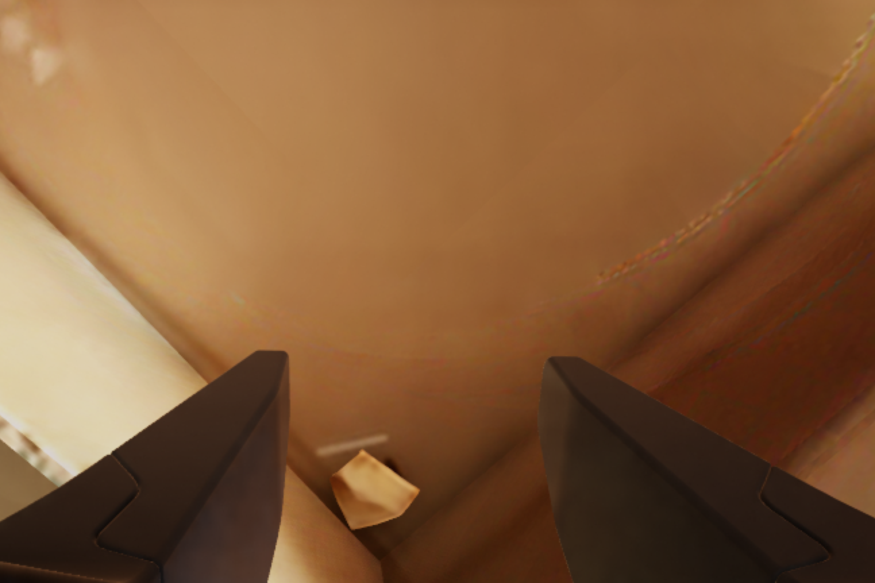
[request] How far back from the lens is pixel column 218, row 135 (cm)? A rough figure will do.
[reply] 20 centimetres
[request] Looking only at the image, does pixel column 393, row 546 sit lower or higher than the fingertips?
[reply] lower
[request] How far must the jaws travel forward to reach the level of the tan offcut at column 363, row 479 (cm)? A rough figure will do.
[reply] 8 centimetres
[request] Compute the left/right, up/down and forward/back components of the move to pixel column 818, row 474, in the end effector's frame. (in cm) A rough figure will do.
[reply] 7 centimetres right, 3 centimetres down and 2 centimetres forward
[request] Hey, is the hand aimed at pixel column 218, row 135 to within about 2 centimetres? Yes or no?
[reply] no
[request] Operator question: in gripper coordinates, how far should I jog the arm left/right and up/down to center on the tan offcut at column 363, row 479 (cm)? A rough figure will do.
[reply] 1 centimetre left, 7 centimetres down
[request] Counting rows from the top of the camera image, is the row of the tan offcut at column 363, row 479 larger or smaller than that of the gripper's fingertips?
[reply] larger
